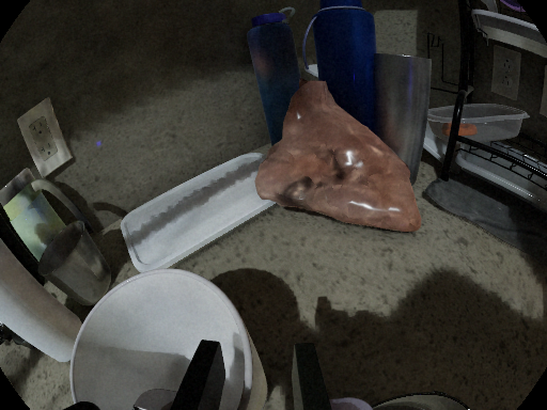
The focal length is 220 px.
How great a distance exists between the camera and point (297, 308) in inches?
7.11

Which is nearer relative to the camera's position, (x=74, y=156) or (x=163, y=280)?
(x=163, y=280)

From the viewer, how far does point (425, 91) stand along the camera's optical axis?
19.7 cm

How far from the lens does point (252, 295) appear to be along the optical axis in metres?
0.20

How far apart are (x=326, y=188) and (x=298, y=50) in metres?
0.39

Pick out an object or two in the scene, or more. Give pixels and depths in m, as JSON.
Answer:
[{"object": "black dish rack", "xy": [464, 91], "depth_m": 0.217}, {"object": "white plastic tray", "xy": [151, 238], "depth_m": 0.256}, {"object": "pinkish irregular slab", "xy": [365, 185], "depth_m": 0.229}]

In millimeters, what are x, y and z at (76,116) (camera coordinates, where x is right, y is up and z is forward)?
(-315, 141, 229)

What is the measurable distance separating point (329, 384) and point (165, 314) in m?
0.13

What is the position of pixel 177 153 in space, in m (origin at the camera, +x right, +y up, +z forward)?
(-0.178, 0.096, 0.373)

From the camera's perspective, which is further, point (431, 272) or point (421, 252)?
point (421, 252)

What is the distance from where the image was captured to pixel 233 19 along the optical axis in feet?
1.02

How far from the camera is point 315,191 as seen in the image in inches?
9.64

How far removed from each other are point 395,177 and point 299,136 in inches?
5.14

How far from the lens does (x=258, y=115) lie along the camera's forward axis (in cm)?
44.4

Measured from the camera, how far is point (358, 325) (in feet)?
0.51

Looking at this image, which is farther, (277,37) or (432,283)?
(277,37)

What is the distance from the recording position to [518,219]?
0.571ft

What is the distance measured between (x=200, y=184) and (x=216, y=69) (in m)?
0.22
